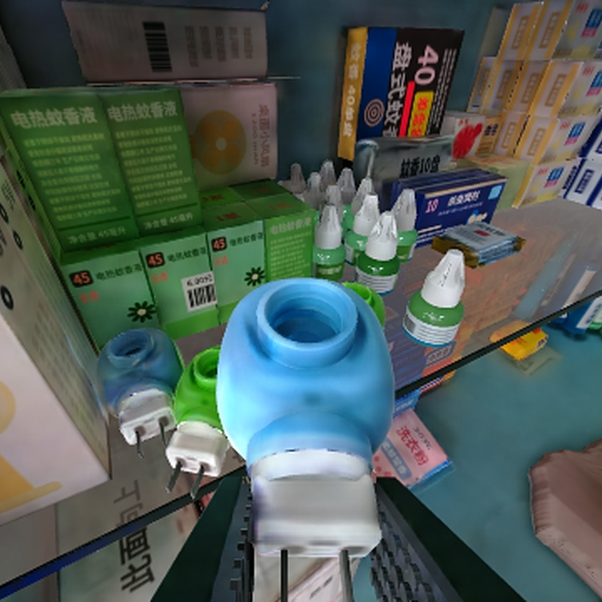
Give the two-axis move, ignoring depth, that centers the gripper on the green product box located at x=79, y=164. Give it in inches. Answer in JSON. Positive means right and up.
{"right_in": -4.8, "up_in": 5.7}
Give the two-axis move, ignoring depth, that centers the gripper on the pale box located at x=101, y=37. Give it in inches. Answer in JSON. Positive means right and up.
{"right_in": -5.3, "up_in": 10.3}
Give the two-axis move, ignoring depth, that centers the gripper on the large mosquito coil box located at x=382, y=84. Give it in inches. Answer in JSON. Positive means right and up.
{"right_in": 4.4, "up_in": 13.5}
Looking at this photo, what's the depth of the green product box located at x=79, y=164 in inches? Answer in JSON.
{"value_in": 7.3}
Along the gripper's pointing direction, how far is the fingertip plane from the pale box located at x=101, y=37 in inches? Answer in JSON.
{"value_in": 5.0}
